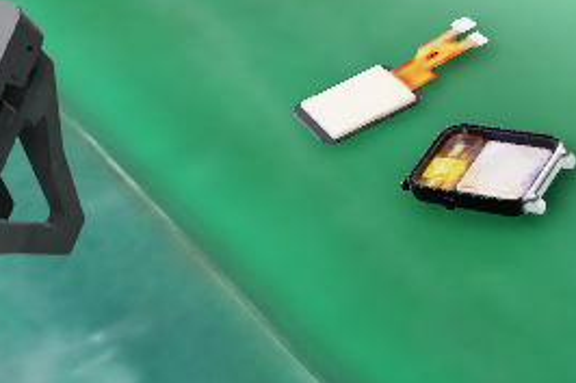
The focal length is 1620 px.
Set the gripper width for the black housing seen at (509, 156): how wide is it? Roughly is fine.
For the black housing seen at (509, 156), the width is 5 centimetres.
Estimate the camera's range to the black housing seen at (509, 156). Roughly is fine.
The z-distance from the camera to the black housing seen at (509, 156) is 56 centimetres.
